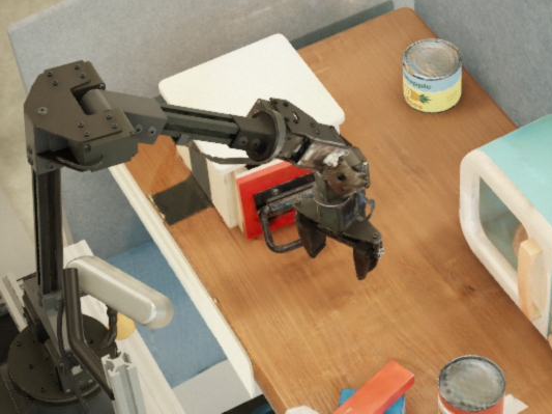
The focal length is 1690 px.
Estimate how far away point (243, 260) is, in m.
1.73
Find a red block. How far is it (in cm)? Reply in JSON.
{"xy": [373, 392], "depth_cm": 155.7}
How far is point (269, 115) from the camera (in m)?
1.49
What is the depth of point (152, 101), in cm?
141.6
